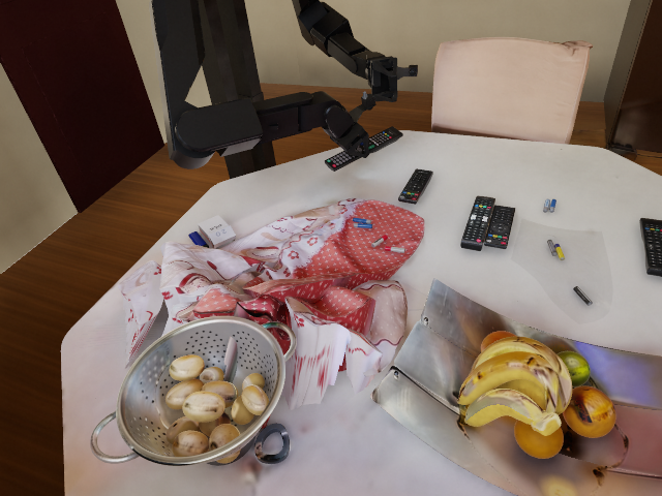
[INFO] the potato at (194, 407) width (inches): 1.6
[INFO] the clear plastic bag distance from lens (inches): 39.2
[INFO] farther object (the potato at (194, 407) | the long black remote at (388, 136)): long black remote
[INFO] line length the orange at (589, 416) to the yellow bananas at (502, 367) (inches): 5.0
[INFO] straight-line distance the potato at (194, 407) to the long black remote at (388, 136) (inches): 33.5
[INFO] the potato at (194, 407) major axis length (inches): 2.3
